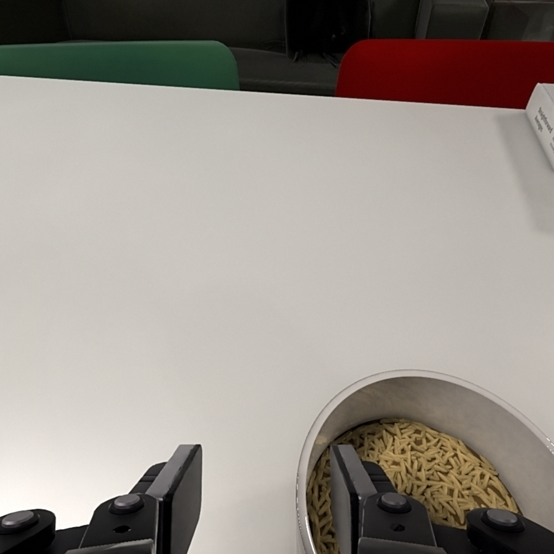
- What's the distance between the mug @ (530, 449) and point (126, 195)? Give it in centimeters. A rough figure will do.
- ~38cm
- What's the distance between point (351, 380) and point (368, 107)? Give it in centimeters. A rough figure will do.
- ~41cm
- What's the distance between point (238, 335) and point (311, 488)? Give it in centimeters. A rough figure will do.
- ~14cm
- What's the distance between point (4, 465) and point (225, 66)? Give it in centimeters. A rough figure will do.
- ~65cm
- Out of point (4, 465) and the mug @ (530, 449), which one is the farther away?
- Point (4, 465)
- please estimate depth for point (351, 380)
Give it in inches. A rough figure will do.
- ~10in
